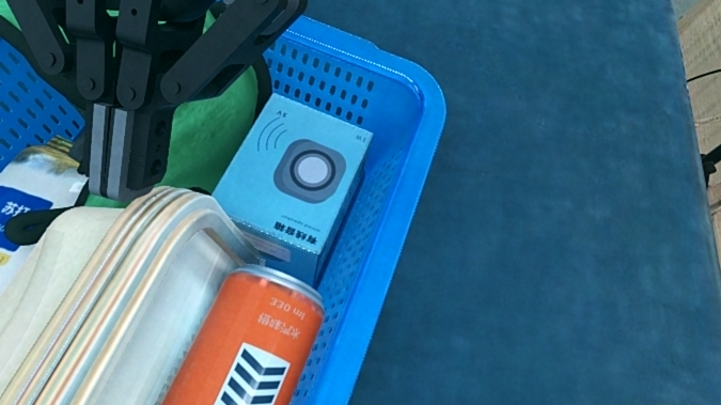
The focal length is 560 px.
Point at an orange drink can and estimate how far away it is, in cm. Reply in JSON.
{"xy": [260, 306], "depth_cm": 27.5}
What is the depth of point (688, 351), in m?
0.411
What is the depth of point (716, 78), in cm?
138.8
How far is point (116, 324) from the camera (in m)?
0.223
